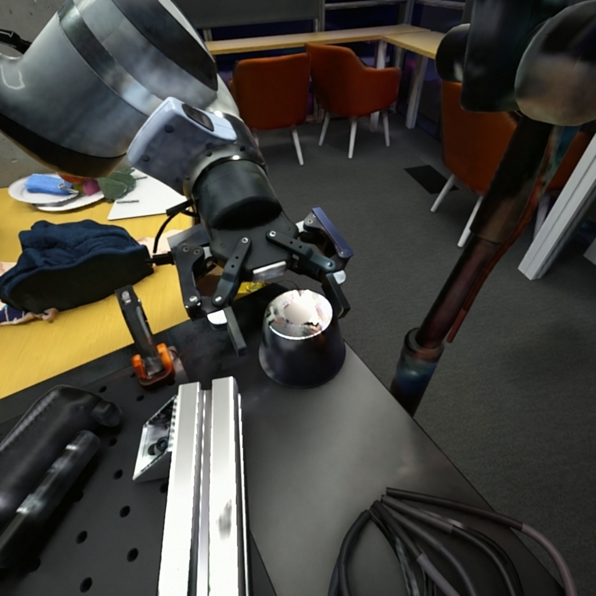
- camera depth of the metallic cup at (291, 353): 0.25 m.
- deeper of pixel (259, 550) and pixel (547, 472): Pixel (547, 472).
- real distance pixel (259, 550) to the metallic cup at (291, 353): 0.12 m.
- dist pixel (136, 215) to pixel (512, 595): 0.90 m.
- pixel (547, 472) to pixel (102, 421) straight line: 1.31 m.
